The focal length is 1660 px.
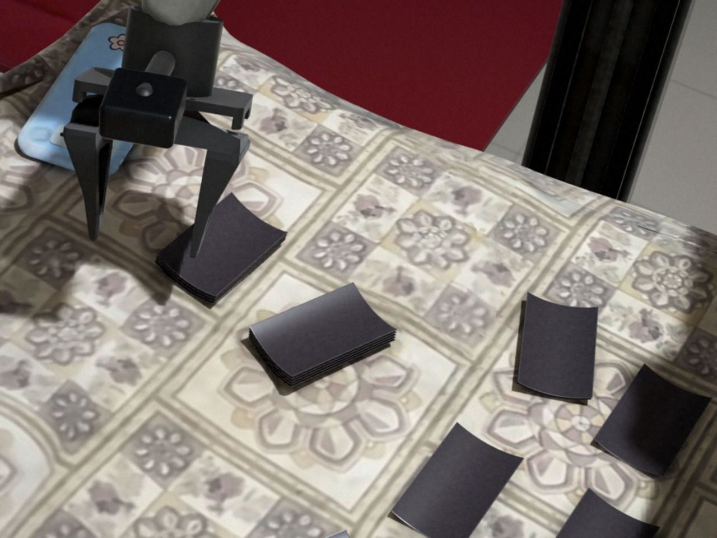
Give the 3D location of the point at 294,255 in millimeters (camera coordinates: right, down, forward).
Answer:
(-43, -9, 1124)

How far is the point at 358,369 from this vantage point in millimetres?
1056

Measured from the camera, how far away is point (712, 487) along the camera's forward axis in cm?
102.7

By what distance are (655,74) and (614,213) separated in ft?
0.725

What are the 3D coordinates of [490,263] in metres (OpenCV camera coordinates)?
(0.090, -0.004, 1.136)

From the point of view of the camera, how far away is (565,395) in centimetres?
105.8

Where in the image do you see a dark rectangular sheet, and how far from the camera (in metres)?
(437, 496), 0.995 metres

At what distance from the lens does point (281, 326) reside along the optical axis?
1.053 meters

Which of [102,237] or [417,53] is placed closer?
[102,237]

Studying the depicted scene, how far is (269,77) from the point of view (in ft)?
4.054

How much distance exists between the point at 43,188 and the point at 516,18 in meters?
1.563

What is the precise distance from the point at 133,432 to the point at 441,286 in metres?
0.239

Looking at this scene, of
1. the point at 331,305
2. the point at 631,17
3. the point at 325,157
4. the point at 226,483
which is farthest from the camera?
the point at 631,17

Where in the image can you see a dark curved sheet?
[553, 341]

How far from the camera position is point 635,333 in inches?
43.81

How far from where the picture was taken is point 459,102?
241.7cm

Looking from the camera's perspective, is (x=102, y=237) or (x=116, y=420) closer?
(x=116, y=420)

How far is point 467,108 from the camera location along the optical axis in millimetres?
2409

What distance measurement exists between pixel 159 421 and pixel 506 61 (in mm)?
1581
